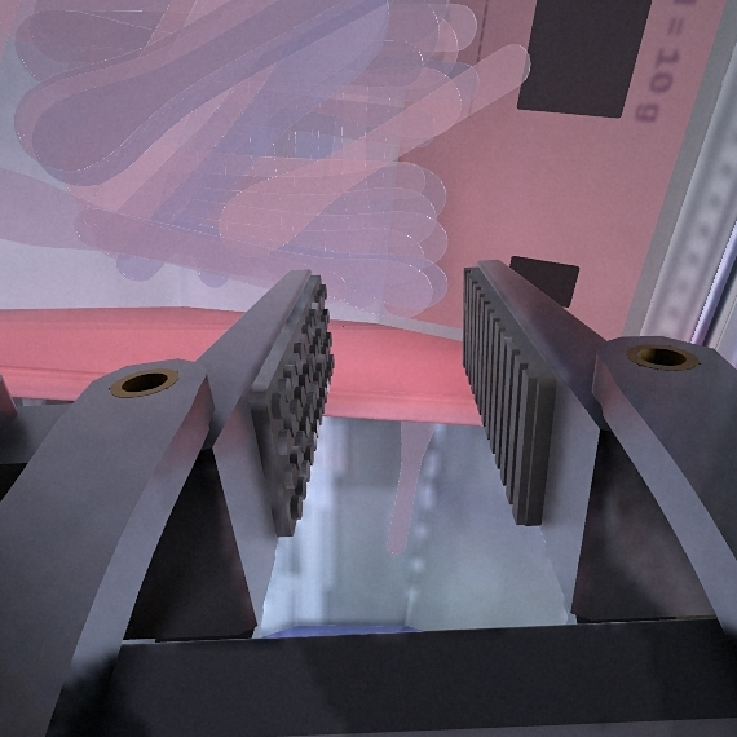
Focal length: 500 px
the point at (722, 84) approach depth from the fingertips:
0.080 m.
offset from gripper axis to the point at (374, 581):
Left 0.012 m, then down 0.244 m.
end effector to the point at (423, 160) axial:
0.109 m.
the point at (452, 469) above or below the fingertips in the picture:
Below.
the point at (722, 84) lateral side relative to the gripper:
Right.
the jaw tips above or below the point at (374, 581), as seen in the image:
Above.
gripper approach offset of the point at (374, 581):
0.152 m.
